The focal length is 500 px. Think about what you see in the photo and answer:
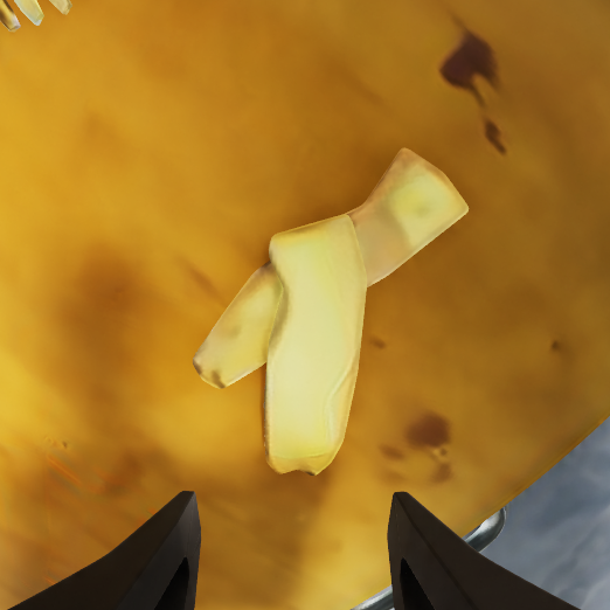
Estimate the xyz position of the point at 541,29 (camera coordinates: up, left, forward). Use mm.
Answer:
(66, -58, 100)

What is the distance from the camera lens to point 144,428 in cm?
13.9

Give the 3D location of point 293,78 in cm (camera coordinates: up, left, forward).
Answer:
(5.1, 0.2, 10.5)

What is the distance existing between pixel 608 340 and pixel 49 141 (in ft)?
0.533

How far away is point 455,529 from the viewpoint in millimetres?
156

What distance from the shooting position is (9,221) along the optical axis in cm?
11.6

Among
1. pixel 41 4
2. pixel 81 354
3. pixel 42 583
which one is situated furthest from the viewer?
pixel 42 583

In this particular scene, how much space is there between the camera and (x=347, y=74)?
0.105m

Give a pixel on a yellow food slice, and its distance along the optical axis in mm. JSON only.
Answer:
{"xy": [333, 285], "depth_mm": 117}

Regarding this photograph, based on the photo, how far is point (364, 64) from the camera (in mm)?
104

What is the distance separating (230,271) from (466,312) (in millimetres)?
61

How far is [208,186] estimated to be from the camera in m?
0.114

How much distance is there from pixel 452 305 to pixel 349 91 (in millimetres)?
59

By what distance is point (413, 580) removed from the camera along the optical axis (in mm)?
89

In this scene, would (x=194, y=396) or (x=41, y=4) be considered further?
(x=194, y=396)

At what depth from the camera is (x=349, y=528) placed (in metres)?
0.154

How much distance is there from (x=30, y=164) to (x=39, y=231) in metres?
0.018

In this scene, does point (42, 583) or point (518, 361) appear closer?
point (518, 361)
